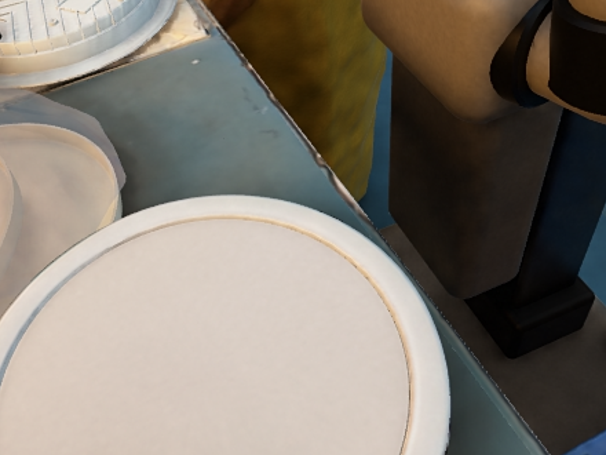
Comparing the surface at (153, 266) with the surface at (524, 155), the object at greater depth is the surface at (524, 155).
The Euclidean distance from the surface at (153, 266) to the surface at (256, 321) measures 5.3 centimeters.
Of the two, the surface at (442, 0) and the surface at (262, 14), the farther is the surface at (262, 14).
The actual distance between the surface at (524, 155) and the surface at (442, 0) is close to 18.5 centimeters.
